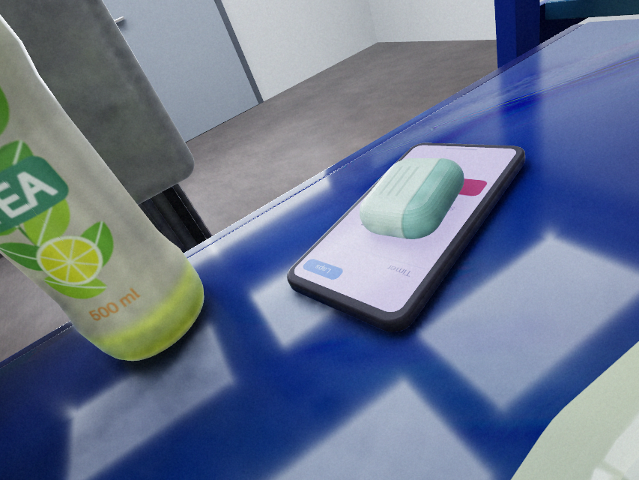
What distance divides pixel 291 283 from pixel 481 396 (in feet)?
0.348

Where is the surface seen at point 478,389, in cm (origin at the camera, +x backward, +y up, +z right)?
(-13.9, -5.5, 5.8)

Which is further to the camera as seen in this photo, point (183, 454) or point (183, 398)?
point (183, 398)

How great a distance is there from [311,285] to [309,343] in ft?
0.101

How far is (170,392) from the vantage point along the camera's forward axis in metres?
0.185

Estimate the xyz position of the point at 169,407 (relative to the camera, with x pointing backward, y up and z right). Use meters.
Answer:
(-0.178, -0.080, -0.071)

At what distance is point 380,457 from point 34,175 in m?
0.169

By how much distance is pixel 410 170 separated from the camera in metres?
0.215

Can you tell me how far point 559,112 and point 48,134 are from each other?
30.3 cm

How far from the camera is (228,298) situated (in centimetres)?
22.7

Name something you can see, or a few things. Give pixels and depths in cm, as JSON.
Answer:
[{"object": "green tea drink bottle", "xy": [7, 184], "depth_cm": 14.4}, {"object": "pale green earbud case", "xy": [420, 195], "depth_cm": 19.4}]

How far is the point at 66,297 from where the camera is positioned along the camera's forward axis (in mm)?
175

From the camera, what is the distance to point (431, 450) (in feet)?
0.421

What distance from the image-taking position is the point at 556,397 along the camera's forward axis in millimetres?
128

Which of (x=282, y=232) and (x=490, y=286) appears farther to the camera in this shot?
(x=282, y=232)

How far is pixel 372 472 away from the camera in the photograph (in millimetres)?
129

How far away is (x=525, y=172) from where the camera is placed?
22.6cm

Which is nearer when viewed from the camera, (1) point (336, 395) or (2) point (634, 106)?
(1) point (336, 395)
